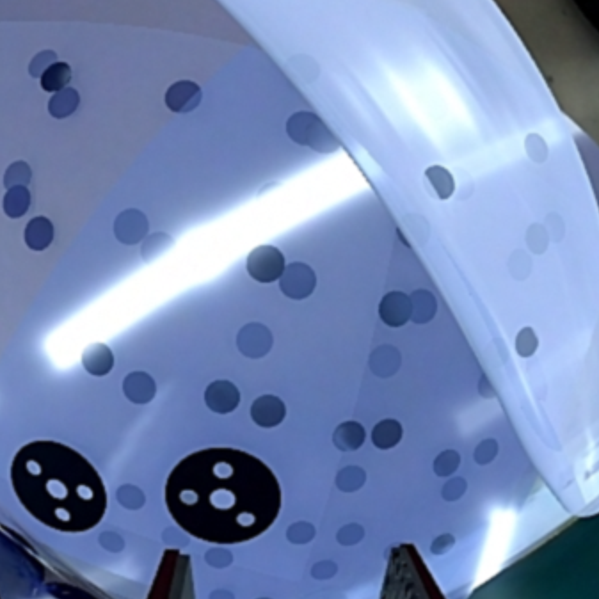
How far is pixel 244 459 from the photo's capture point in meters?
0.143

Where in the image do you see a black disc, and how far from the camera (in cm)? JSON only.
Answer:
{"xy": [207, 480], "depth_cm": 14.3}

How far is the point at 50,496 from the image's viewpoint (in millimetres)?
137

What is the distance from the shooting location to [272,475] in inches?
5.72

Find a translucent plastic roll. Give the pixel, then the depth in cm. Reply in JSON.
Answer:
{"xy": [514, 279], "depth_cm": 11.0}

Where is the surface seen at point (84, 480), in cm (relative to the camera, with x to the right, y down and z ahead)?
(-8.7, 7.1, 13.8)

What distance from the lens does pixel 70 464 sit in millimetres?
136

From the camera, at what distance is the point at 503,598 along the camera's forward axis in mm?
186

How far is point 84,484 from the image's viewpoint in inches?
5.42

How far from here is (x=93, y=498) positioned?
5.46 inches

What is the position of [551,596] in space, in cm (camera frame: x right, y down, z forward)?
(18.4, 18.8, 19.3)

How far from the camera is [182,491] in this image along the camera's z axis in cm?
14.2
